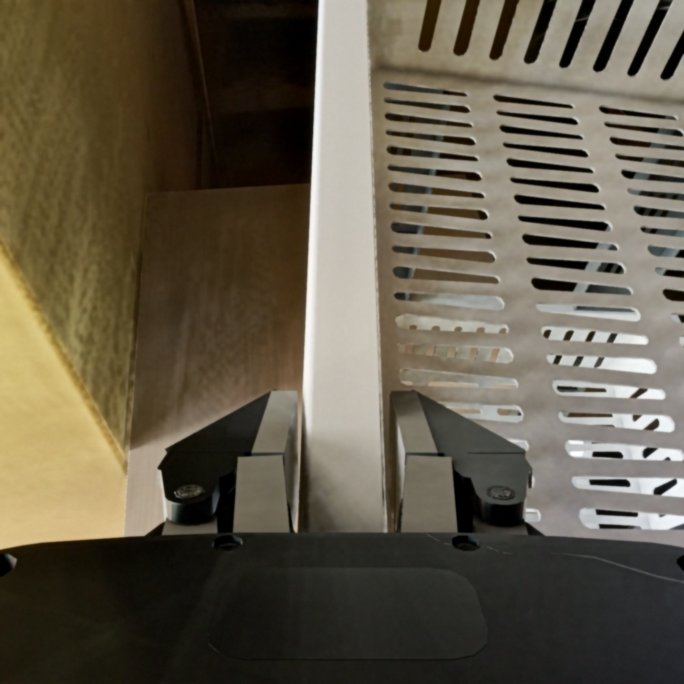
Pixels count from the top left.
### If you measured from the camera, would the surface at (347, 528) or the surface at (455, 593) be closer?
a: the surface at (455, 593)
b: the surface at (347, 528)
a

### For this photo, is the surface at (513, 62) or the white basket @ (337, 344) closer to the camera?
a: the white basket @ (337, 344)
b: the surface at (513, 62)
a

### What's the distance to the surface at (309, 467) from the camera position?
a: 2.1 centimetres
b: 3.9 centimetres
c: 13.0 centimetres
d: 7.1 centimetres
c

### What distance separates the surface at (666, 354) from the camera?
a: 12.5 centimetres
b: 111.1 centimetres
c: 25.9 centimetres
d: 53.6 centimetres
c

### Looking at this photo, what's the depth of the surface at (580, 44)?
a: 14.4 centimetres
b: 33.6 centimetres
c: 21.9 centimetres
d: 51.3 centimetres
b

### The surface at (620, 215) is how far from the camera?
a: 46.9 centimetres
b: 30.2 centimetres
b

